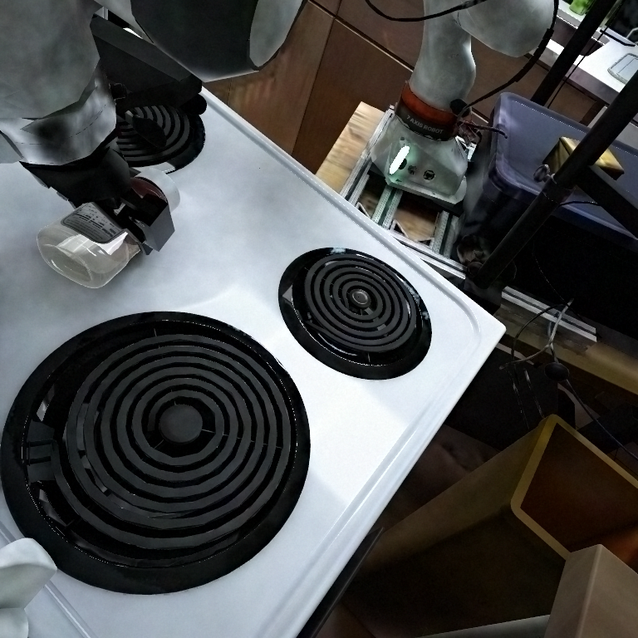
Determine whether the spot at (7, 428) is positioned farther from the camera than the spot at (451, 458). no
What distance is the spot at (512, 36) from the camera at? Roughly is fine. 72 cm
I'd like the distance from the camera to the spot at (391, 451). Roughly is fine. 46 cm
Is the spot at (7, 314) further back in the scene than the spot at (368, 70)? no
Depth of the spot at (489, 149) from the viewer? Roughly is fine. 90 cm
